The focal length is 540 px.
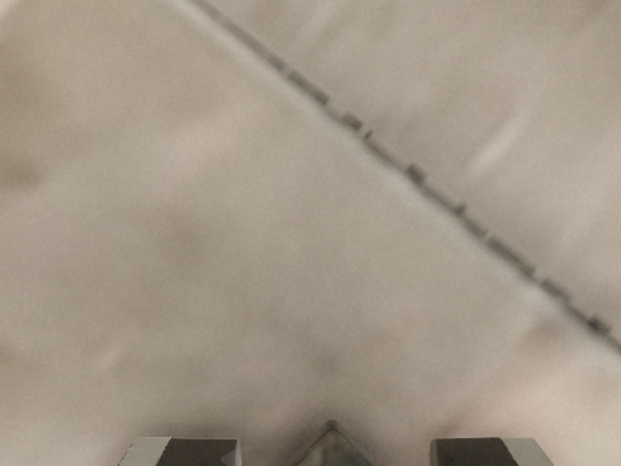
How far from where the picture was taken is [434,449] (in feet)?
0.263

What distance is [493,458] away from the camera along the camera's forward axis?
74 millimetres

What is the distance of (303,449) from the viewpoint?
0.270ft

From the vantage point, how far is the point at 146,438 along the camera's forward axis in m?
0.080

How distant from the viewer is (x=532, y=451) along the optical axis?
76 mm

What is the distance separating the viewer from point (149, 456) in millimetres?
76

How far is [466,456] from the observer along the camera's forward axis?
75mm

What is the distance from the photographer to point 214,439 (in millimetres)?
80

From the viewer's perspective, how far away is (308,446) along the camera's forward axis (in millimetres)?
81
